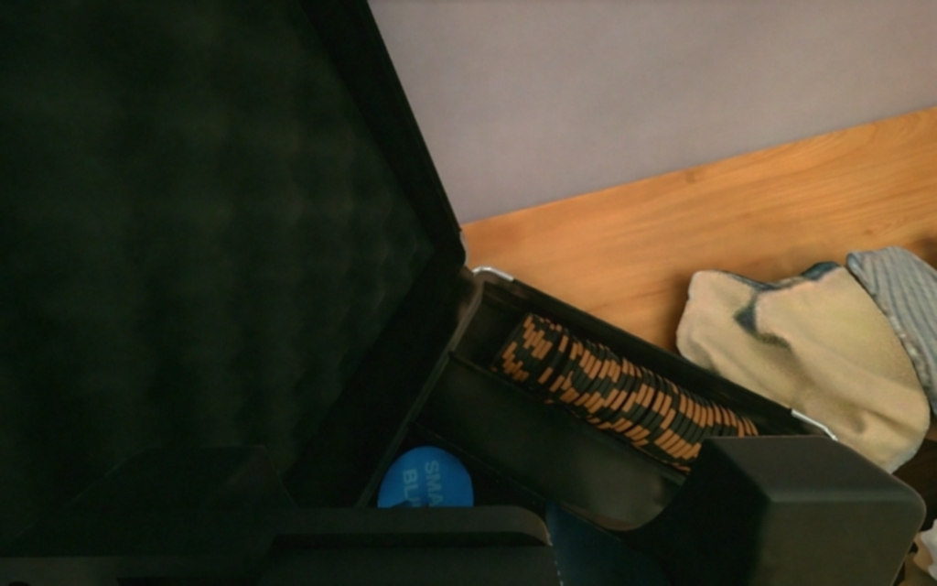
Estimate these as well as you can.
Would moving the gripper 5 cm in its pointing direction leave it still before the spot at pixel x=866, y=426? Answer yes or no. No
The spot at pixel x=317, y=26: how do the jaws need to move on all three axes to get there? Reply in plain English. About 5.4 cm to the left, 18.0 cm up and 2.0 cm forward.
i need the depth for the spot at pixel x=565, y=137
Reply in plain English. Looks like 21.4 cm.
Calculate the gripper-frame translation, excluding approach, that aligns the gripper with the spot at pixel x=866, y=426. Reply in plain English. That's 20.0 cm to the right and 1.3 cm up.
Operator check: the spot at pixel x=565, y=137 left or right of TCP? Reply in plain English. Right.
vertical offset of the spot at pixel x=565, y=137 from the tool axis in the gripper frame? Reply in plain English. You need 16.2 cm up.
